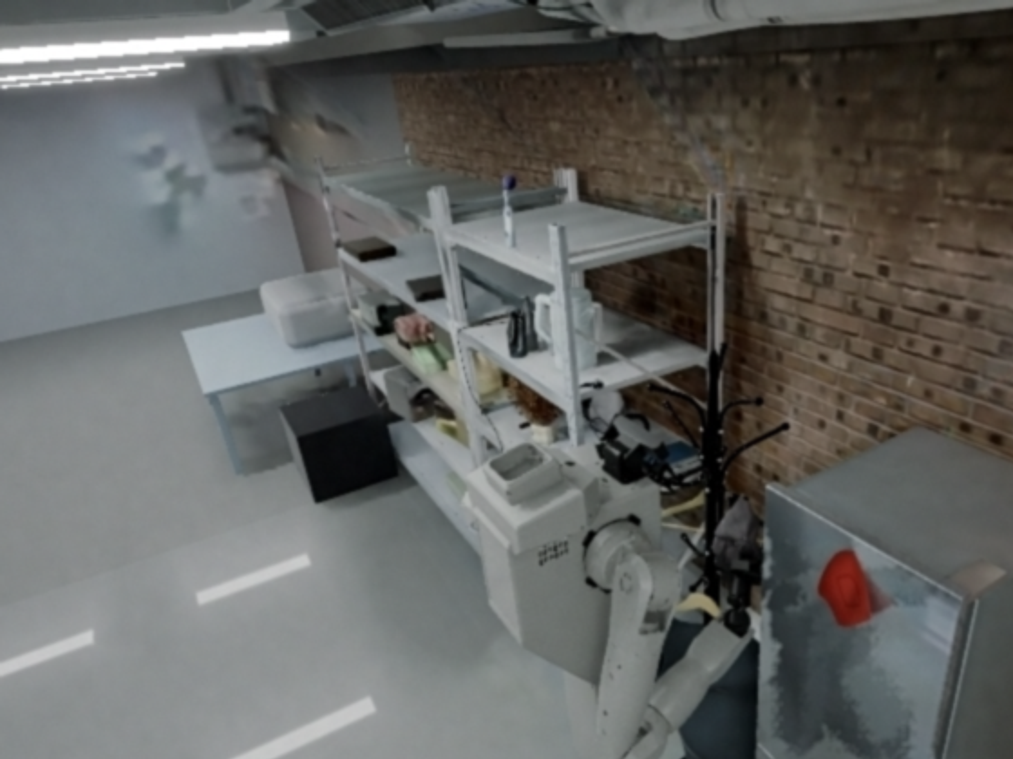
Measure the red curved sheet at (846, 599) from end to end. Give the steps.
True size: about 15.3 cm
Opposite edges: (832, 557), (854, 624)
Size in the image = sqrt((854 - 832)^2 + (624 - 557)^2) = 71 px
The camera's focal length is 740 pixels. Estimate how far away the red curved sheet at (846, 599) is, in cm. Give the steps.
Depth = focal length * true size / size in the image = 740 * 15.3 / 71 = 159.5 cm
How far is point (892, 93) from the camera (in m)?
1.815
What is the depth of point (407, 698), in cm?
322.0
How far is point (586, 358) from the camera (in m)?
2.545
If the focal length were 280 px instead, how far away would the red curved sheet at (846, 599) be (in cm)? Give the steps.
Depth = focal length * true size / size in the image = 280 * 15.3 / 71 = 60.3 cm
